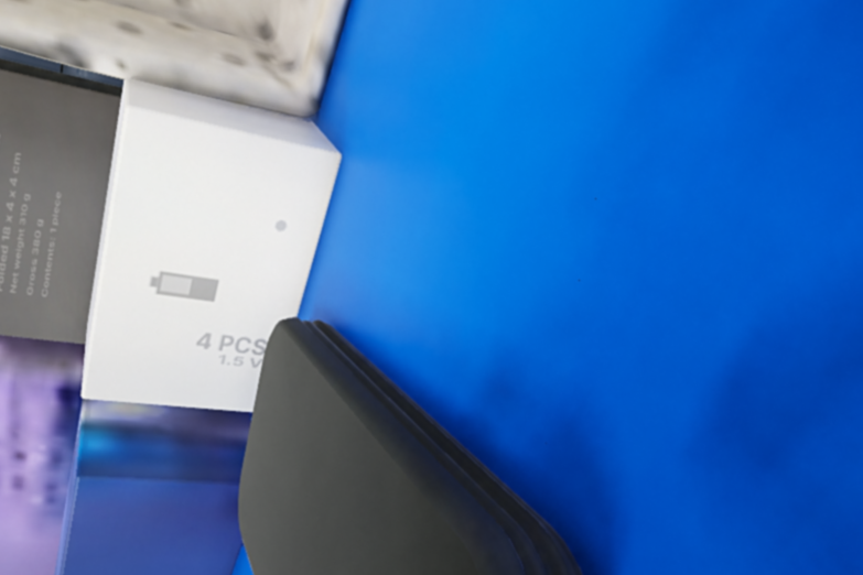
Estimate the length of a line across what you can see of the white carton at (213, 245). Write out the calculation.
Physical span ≈ 14.4 cm
Opposite edges: (189, 407), (235, 102)
Apparent span = √((235 - 189)² + (407 - 102)²) = 308 px
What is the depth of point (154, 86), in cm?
32.4
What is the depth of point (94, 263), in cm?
39.2
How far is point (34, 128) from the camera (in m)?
0.378
